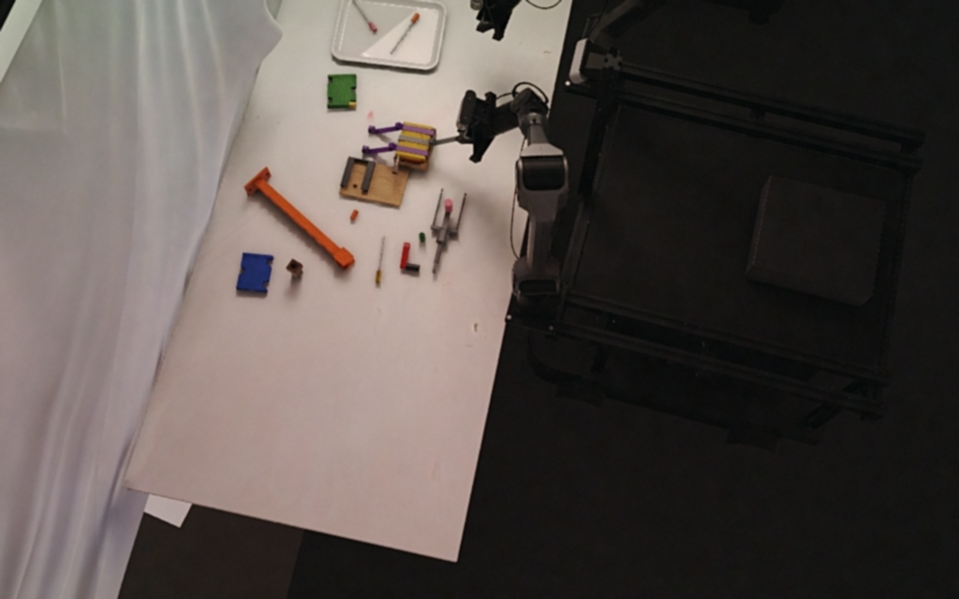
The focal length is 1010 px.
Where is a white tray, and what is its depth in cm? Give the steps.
Pixel: (426, 30)
Endpoints: (336, 24), (442, 36)
Size in the image = sqrt((442 - 336)**2 + (36 - 24)**2) = 107 px
Actual size ~ 26.1 cm
Distance = focal length * actual size / size in the image = 1010 * 26.1 / 107 = 246.4 cm
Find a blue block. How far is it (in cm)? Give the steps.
Pixel: (251, 278)
Endpoints: (251, 290), (258, 253)
Size in the image = sqrt((258 - 251)**2 + (290 - 253)**2) = 38 px
Actual size ~ 8.7 cm
Distance = focal length * actual size / size in the image = 1010 * 8.7 / 38 = 231.2 cm
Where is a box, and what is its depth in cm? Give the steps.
Pixel: (829, 249)
Endpoints: (755, 226), (878, 255)
Size in the image = sqrt((878 - 755)**2 + (255 - 226)**2) = 126 px
Actual size ~ 26.9 cm
Distance = focal length * actual size / size in the image = 1010 * 26.9 / 126 = 215.6 cm
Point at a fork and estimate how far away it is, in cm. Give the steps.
Pixel: (449, 204)
Endpoints: (435, 273), (450, 199)
Size in the image = sqrt((450 - 435)**2 + (273 - 199)**2) = 76 px
Actual size ~ 16.7 cm
Distance = focal length * actual size / size in the image = 1010 * 16.7 / 76 = 221.9 cm
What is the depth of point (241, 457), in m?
2.10
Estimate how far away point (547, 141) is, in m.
1.88
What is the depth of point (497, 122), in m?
2.09
